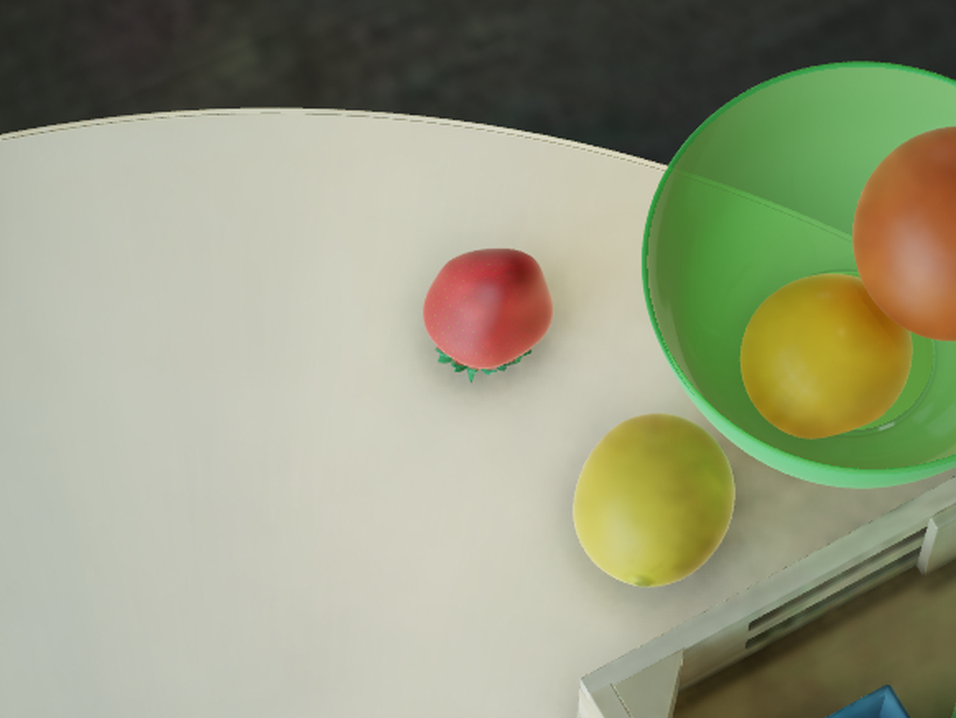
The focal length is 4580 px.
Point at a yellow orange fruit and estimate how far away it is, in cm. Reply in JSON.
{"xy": [833, 386], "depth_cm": 157.6}
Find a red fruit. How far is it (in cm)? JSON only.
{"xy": [479, 328], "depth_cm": 159.1}
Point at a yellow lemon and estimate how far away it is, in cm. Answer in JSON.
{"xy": [650, 496], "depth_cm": 155.8}
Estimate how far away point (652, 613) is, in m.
1.600
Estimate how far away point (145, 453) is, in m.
1.615
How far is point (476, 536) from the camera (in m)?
1.608
